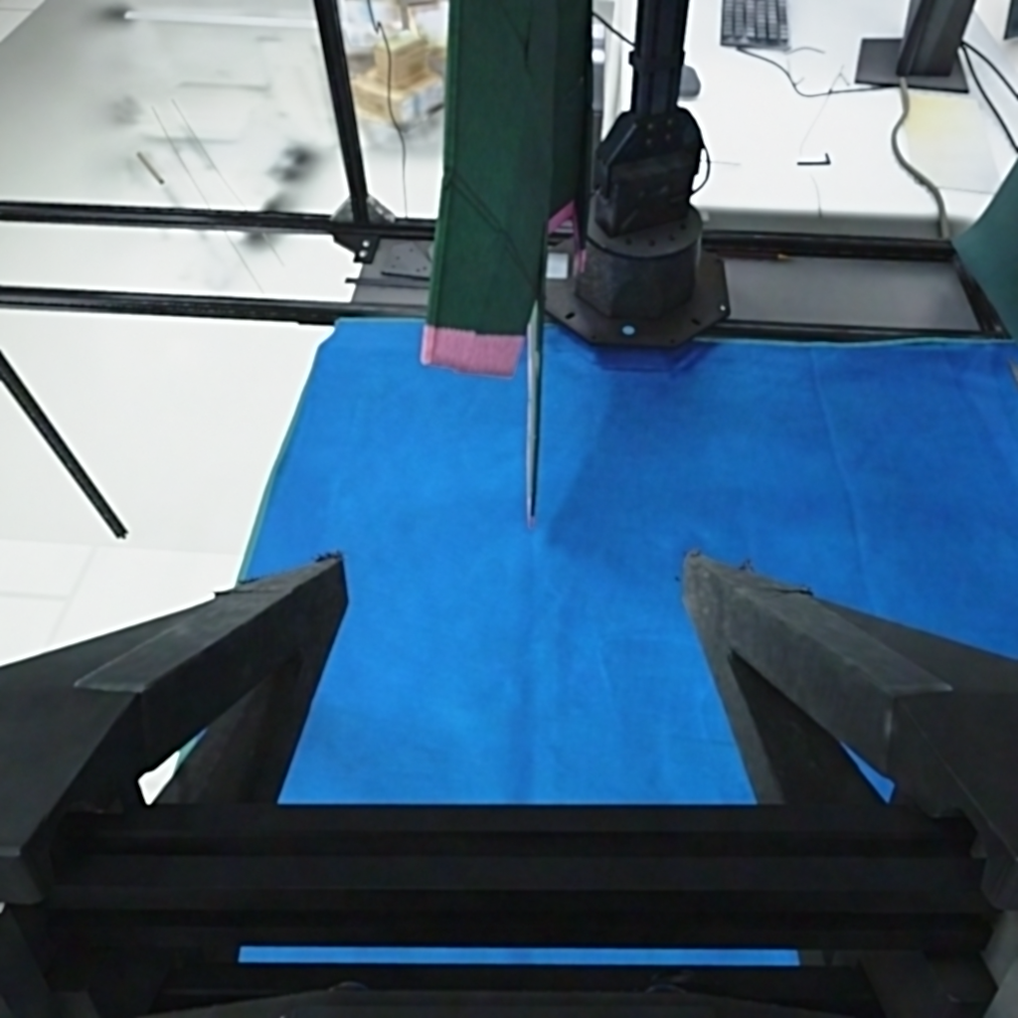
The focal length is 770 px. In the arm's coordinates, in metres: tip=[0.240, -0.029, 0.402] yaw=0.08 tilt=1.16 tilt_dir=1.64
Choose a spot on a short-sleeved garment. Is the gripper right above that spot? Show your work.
Short-sleeved garment: pixel (500, 248)
Spot straight below the gripper: (513, 918)
Gap right in the picture ≈ -0.004 m
Gap up in the picture ≈ 0.182 m
Picture right, in the arm's axes = (cos(yaw), sin(yaw)) = (cos(0.08), sin(0.08)) = (0.997, 0.080)
Picture up, in the arm's axes = (-sin(yaw), cos(yaw)) = (-0.080, 0.997)
Move = gap right · picture right + gap up · picture up = -0.004 · (0.997, 0.080) + 0.182 · (-0.080, 0.997) = (-0.019, 0.181) m
Target = tip + move = (0.240, -0.029) + (-0.019, 0.181) = (0.221, 0.152) m
Length of the move = √((-0.019)² + 0.181²) = 0.182 m
Lined up (within 0.02 m)? 0.182 ≥ 0.02, so no
